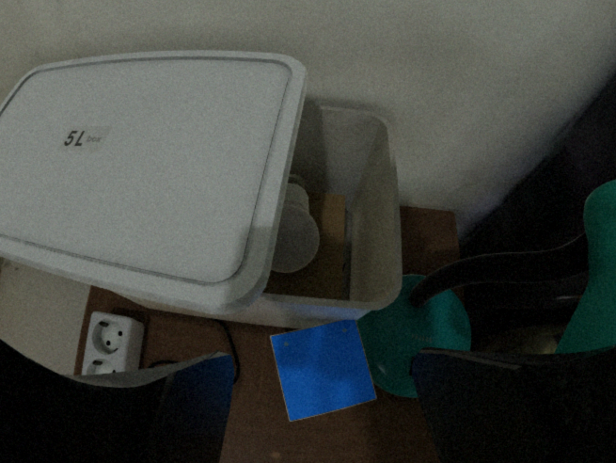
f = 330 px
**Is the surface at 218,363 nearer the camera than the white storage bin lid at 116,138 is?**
Yep

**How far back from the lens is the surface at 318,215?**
Approx. 316 mm

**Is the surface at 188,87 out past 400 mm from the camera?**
Nope

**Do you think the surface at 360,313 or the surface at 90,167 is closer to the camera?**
The surface at 90,167

